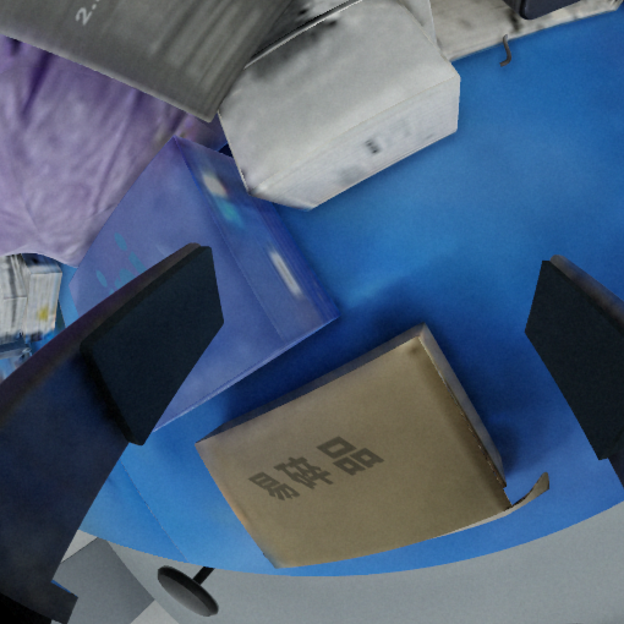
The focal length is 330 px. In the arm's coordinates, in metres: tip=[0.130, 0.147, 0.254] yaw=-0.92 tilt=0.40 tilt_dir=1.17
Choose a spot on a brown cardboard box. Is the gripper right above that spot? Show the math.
Brown cardboard box: at (387, 450)
Where the gripper would land: (423, 266)
Offset right in the image ≈ -0.012 m
Offset up in the image ≈ -0.130 m
Image right, in the arm's axes = (cos(yaw), sin(yaw)) = (cos(-0.92), sin(-0.92)) = (0.606, -0.796)
Image up, in the arm's axes = (-sin(yaw), cos(yaw)) = (0.796, 0.606)
Move = offset right × image right + offset up × image up = -0.012 × (0.606, -0.796) + (-0.130) × (0.796, 0.606) = (-0.111, -0.069) m
Target = tip + move = (0.130, 0.147) + (-0.111, -0.069) = (0.019, 0.078) m
Distance to move = √((-0.111)² + (-0.069)²) = 0.131 m
Lined up (within 0.02 m)? 0.131 ≥ 0.02, so no
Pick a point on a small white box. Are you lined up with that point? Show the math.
Small white box: at (284, 136)
Where the gripper would land: (423, 266)
Offset right in the image ≈ -0.076 m
Offset up in the image ≈ 0.077 m
Image right, in the arm's axes = (cos(yaw), sin(yaw)) = (cos(-0.92), sin(-0.92)) = (0.606, -0.796)
Image up, in the arm's axes = (-sin(yaw), cos(yaw)) = (0.796, 0.606)
Move = offset right × image right + offset up × image up = -0.076 × (0.606, -0.796) + 0.077 × (0.796, 0.606) = (0.015, 0.107) m
Target = tip + move = (0.130, 0.147) + (0.015, 0.107) = (0.145, 0.254) m
Distance to move = √(0.015² + 0.107²) = 0.108 m
Lined up (within 0.02 m)? 0.108 ≥ 0.02, so no
